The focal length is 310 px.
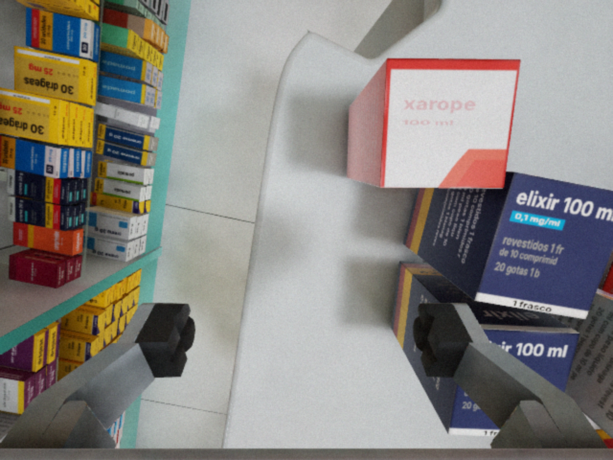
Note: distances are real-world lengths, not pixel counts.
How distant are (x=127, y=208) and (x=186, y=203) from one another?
19.9cm

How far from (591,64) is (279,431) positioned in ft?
1.408

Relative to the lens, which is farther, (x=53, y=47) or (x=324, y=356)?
(x=53, y=47)

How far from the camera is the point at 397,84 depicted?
5.51 inches

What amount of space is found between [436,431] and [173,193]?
94.3cm

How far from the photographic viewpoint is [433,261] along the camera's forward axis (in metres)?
0.212

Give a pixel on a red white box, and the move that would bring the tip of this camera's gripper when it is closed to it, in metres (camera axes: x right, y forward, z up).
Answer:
(427, 147), offset (0.058, 0.036, 0.068)

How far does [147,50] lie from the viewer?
0.727 meters

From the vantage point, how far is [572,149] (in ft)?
0.857

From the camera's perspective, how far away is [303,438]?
0.317m

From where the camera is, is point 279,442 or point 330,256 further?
point 279,442

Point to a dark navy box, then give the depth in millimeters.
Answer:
(556, 229), 153 millimeters

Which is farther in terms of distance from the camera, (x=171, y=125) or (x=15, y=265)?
(x=171, y=125)

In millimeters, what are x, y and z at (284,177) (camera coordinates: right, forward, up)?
(-18, 264, 44)

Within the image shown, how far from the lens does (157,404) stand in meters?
1.151

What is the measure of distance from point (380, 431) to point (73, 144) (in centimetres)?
68.4

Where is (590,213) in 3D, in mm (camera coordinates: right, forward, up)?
(139, 151, 8)

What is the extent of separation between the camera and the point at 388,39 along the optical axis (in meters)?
0.359

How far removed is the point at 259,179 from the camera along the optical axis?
99.5 centimetres
